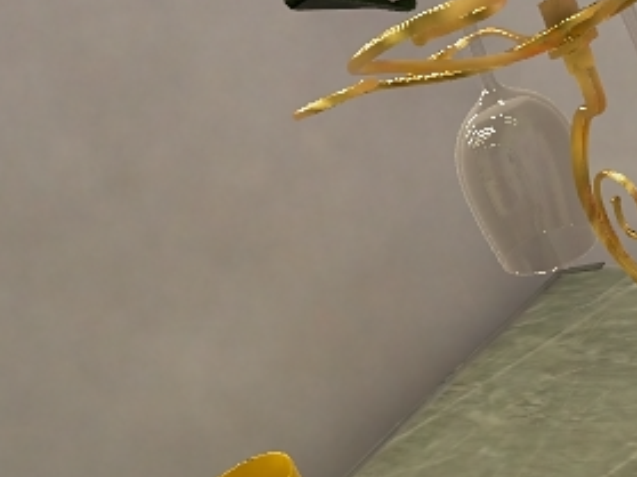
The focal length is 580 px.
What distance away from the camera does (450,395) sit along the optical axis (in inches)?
25.30

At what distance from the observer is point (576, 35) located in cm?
24.5

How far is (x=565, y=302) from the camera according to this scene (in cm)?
70.3

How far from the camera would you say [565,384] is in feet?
1.778

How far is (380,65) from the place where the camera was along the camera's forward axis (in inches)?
8.10

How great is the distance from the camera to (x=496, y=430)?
0.535 metres

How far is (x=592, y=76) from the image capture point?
0.252m

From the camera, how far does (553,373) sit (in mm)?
571

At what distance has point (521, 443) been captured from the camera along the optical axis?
49.5cm
